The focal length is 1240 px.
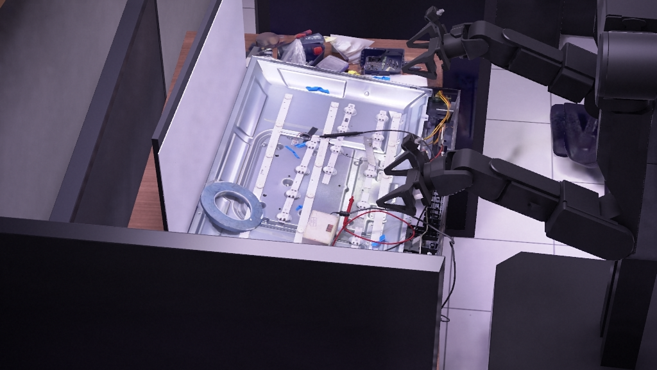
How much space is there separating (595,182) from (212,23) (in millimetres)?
1759

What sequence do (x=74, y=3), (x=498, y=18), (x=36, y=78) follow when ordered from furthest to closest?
(x=498, y=18) > (x=74, y=3) > (x=36, y=78)

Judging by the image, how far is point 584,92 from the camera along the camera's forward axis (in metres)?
2.778

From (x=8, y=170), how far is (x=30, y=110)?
0.169 meters

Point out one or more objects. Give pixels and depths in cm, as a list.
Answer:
- led strip (326, 169): 263.4 cm
- blue tape roll (256, 209): 251.7 cm
- opened television (237, 165): 261.3 cm

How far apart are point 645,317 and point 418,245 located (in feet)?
2.133

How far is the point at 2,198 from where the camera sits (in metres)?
2.687

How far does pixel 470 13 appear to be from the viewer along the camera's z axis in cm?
317.0

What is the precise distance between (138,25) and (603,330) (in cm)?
132.5

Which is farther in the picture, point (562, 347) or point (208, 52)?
point (562, 347)

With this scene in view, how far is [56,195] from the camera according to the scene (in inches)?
119.06

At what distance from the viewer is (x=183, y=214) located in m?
2.374

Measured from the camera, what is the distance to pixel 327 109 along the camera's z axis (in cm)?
280.6

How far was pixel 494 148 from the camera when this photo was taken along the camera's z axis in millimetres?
3980

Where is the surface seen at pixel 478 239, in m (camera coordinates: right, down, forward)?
(0.442, 0.161, 3.649)

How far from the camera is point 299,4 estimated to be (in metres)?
3.194

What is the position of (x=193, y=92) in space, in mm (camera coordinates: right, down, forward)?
(-258, -177, 2369)

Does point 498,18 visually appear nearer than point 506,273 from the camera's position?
No
